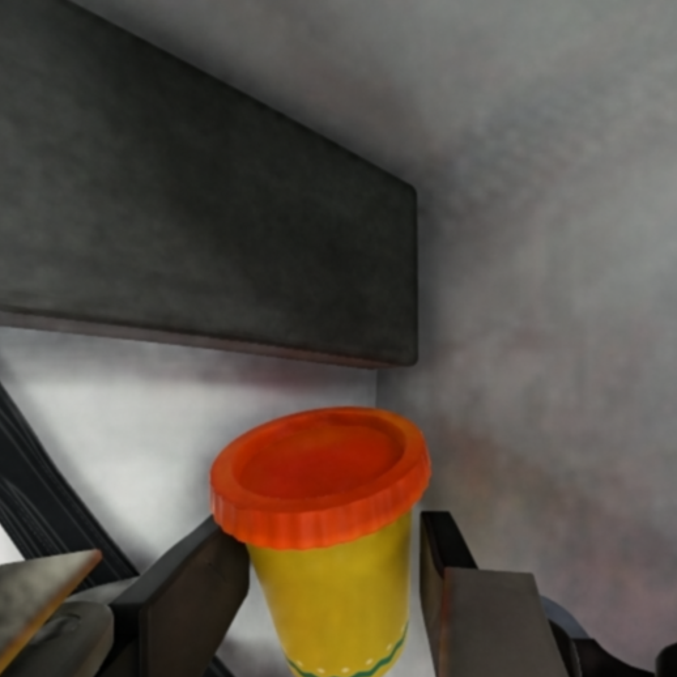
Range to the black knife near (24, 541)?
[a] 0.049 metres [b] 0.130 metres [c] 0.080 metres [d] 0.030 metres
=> [c]
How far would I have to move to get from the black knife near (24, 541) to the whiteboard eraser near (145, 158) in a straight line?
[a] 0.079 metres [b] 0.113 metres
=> [a]
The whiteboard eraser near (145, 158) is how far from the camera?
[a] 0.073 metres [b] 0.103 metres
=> [a]
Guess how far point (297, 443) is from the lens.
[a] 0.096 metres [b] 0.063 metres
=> [a]
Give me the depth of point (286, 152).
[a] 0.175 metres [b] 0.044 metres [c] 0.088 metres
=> [c]
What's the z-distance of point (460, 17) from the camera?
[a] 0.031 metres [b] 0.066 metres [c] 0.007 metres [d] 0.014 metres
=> [b]
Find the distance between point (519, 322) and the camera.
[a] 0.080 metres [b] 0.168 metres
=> [a]
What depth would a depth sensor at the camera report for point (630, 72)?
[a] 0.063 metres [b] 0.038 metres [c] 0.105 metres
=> [a]
